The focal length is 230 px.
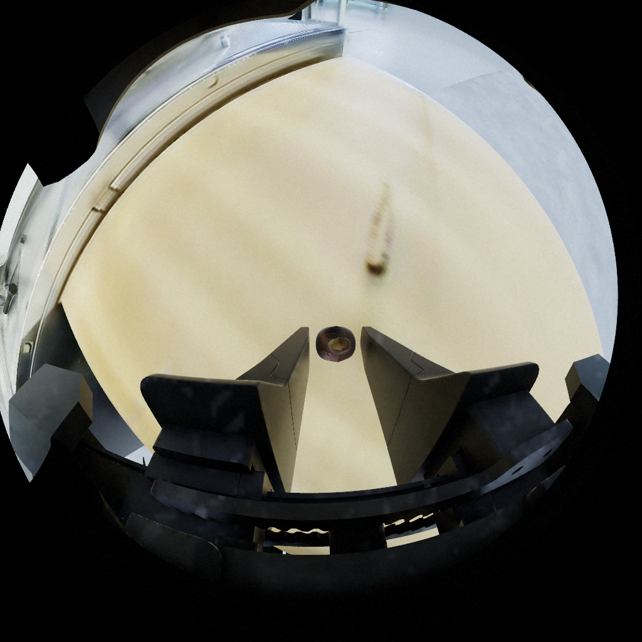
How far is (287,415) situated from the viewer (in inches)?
2.38

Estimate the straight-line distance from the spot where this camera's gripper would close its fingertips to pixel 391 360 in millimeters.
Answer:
43

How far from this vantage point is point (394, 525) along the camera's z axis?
0.129 ft

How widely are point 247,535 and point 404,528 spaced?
38 mm

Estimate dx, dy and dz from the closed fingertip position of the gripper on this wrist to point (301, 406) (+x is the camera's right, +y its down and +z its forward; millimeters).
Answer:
(-13, 26, -27)

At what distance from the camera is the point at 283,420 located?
0.182 ft

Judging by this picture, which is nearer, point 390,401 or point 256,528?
point 256,528

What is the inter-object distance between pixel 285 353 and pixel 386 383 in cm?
3.8

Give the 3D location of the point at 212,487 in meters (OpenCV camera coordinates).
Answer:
(-0.022, 0.034, 0.035)

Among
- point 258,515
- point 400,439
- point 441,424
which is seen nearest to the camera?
point 258,515

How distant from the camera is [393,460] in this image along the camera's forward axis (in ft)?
0.24

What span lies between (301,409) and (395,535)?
0.06 meters

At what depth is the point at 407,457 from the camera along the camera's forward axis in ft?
0.20

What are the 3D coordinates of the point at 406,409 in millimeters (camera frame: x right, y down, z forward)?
(26, 27, 64)

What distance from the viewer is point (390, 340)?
3.53 inches

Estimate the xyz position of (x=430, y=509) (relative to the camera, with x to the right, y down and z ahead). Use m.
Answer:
(0.020, 0.034, 0.028)

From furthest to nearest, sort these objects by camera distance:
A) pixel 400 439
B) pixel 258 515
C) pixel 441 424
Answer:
pixel 400 439, pixel 441 424, pixel 258 515

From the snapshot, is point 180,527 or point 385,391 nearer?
point 180,527

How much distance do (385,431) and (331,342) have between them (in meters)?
0.04

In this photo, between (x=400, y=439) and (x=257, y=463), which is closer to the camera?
(x=257, y=463)

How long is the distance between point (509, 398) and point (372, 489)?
40 mm

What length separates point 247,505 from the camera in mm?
27

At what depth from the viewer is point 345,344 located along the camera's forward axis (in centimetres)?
8.8

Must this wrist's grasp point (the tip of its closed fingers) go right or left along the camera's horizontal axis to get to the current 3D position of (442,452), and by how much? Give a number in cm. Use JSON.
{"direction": "right", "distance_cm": 2.8}

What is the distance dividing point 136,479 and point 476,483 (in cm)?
7.5

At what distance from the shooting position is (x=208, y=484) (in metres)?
0.04
